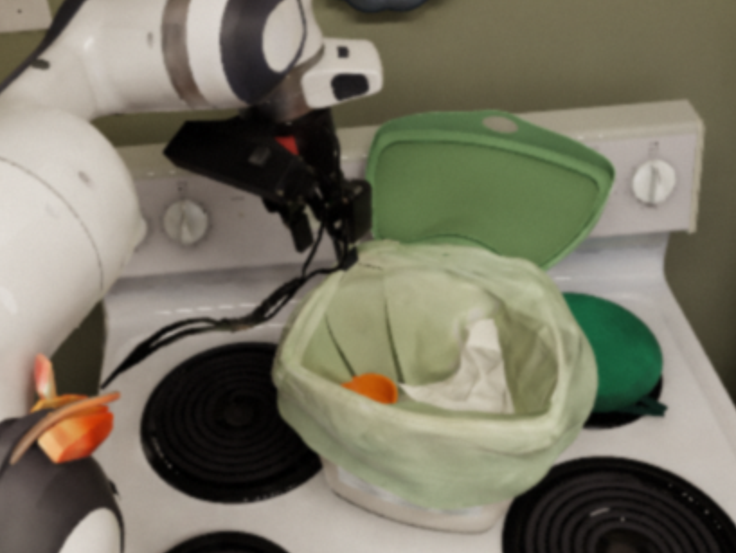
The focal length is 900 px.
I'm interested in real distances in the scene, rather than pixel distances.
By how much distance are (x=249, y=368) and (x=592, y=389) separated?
0.45 m

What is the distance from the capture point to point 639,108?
1.12 meters

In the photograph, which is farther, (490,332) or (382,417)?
(490,332)

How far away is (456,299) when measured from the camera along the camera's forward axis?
36.88 inches

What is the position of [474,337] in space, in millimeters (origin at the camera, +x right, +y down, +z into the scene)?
(106, 62, 914)

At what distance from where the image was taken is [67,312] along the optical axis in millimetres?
434

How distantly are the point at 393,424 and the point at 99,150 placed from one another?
0.44 metres

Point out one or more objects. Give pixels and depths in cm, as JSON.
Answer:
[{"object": "container", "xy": [411, 294], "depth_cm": 93.5}]

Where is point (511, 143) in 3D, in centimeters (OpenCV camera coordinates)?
(16.9, -15.7, 106.9)

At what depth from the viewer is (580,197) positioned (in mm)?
1007

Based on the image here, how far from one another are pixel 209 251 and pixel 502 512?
1.497 feet

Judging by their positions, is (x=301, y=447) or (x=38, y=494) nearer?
(x=38, y=494)

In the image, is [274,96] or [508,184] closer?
[274,96]

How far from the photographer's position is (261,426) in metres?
1.05

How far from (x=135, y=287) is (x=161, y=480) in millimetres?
284

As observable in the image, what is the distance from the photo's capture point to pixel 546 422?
0.81 m

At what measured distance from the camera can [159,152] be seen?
107.3cm

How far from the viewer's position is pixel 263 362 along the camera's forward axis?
1127 millimetres
